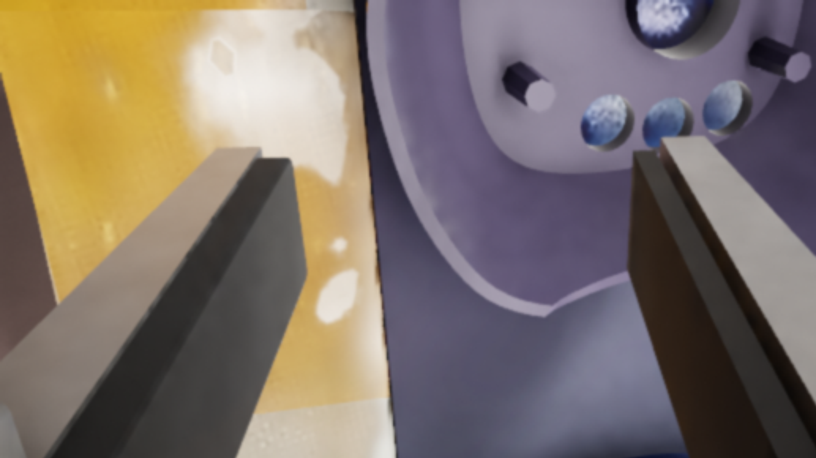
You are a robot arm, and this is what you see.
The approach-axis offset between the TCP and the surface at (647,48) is 8.7 cm.
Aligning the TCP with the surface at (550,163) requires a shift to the right.
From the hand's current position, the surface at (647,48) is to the right.
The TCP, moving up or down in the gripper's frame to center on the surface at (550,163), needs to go 2.4 cm down.
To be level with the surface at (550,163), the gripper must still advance 8.1 cm.
